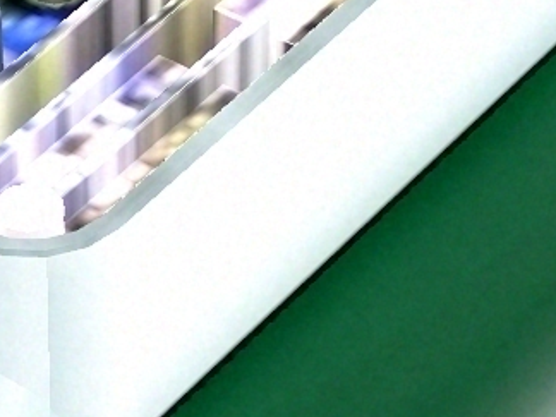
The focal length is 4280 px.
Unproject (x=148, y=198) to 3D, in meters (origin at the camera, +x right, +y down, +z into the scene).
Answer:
(-0.010, -0.001, 0.343)

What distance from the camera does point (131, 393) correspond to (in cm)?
35.4

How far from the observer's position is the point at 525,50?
15.48 inches

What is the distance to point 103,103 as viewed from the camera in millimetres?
375

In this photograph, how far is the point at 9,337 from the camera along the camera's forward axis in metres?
0.343

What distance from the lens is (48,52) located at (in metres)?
0.376

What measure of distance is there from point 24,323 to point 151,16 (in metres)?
0.055

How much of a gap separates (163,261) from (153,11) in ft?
0.151

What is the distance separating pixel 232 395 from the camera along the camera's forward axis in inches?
14.41

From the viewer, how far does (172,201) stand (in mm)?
346

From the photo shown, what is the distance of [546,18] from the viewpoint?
394 mm

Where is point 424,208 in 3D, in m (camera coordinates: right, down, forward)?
(0.013, 0.000, 0.385)

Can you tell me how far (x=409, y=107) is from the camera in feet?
1.236

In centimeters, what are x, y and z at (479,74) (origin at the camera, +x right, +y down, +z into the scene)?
(1.8, -1.2, 38.7)
